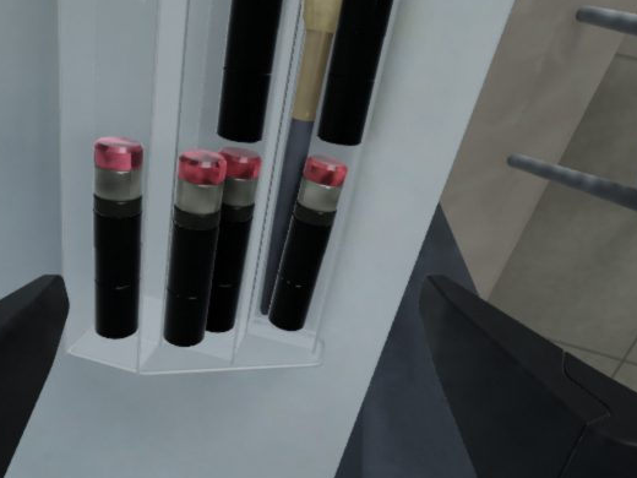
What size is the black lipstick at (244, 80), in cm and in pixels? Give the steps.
Real span: about 4.1 cm
Endpoints: (236, 141), (253, 24)
Span in pixels = sqrt((253 - 236)^2 + (141 - 24)^2) = 118 px
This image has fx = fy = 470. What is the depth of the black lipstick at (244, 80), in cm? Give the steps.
Distance from the camera = focal length * real span / span in pixels = 470 * 4.1 / 118 = 16.3 cm
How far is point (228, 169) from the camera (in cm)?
18.1
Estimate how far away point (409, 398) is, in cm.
37.1
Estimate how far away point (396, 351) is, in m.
0.43
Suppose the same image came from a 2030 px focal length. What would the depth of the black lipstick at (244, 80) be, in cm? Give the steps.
Distance from the camera = focal length * real span / span in pixels = 2030 * 4.1 / 118 = 70.5 cm
